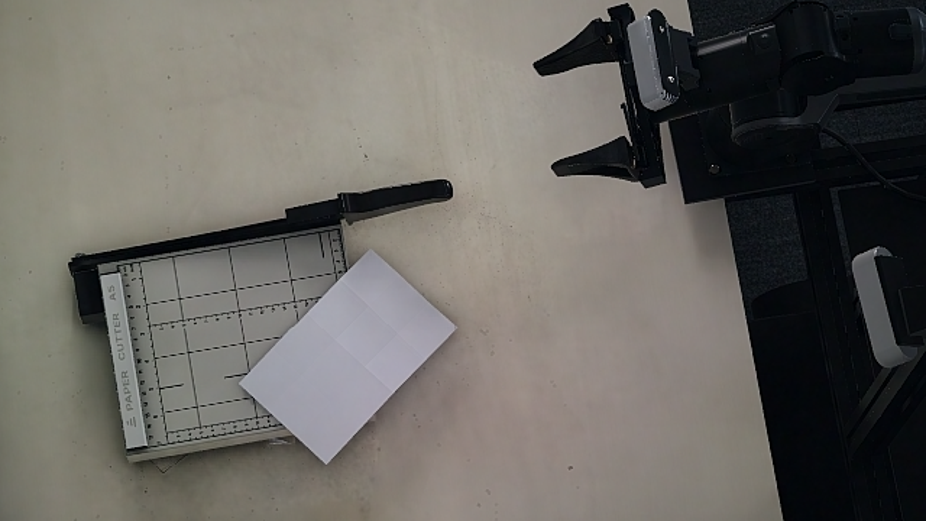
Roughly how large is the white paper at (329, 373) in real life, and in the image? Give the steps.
Real size ≈ 17.0 cm
Edges: (282, 423), (412, 287)
Size in pixels = √((412 − 282)² + (423 − 287)²) = 188 px
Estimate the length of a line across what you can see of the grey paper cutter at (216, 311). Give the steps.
Real size ≈ 18.8 cm
Edges: (204, 240), (239, 444)
Size in pixels = √((239 − 204)² + (444 − 240)²) = 207 px
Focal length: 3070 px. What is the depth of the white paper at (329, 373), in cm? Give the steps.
Depth = focal length × real size / size in pixels = 3070 × 17.0 / 188 = 277.6 cm
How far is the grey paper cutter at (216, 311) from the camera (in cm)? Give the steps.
Depth = focal length × real size / size in pixels = 3070 × 18.8 / 207 = 278.8 cm
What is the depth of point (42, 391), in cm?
272.8
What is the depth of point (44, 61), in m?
2.82
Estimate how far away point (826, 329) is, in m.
2.78
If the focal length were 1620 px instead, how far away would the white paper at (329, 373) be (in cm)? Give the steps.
Depth = focal length × real size / size in pixels = 1620 × 17.0 / 188 = 146.5 cm
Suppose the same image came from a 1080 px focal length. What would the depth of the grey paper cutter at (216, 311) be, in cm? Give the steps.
Depth = focal length × real size / size in pixels = 1080 × 18.8 / 207 = 98.1 cm
